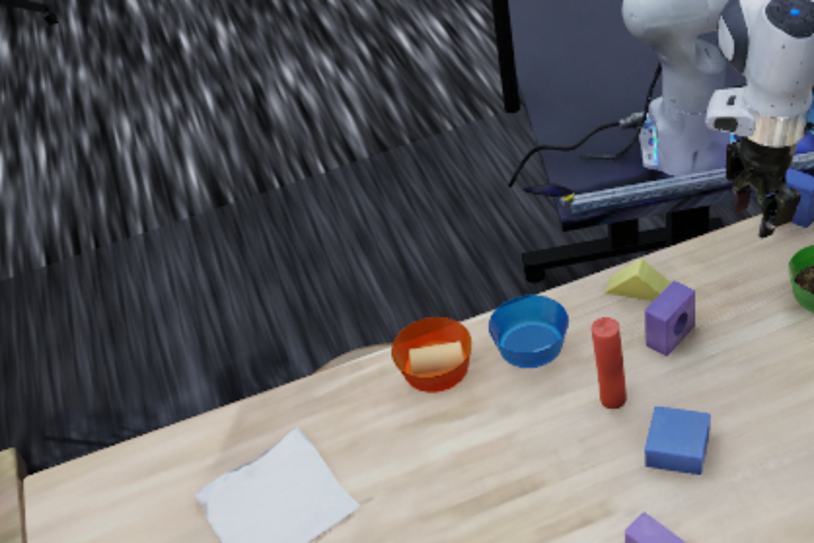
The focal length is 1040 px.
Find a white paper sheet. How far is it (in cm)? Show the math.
Position in the image: (291, 514)
Edge pixels: (218, 538), (328, 468)
Size in the image = √((328 - 218)² + (538 - 468)²) = 130 px
Physical size ≈ 17.0 cm
Distance from the camera = focal length × physical size / size in the image = 1040 × 17.0 / 130 = 136.0 cm
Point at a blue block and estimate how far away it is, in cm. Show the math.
Position in the image: (680, 429)
Edge pixels: (672, 470), (682, 409)
Size in the image = √((682 - 672)² + (470 - 409)²) = 62 px
Physical size ≈ 8.4 cm
Distance from the camera = focal length × physical size / size in the image = 1040 × 8.4 / 62 = 140.9 cm
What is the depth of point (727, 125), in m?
1.384
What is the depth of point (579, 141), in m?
2.030
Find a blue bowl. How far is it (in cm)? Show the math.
Position in the image: (515, 322)
Edge pixels: (489, 330), (566, 330)
Size in the image = 566 - 489 = 77 px
Physical size ≈ 11.6 cm
Distance from the camera = focal length × physical size / size in the image = 1040 × 11.6 / 77 = 156.7 cm
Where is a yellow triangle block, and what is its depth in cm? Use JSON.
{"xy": [647, 281], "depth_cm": 158.1}
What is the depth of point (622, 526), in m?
1.325
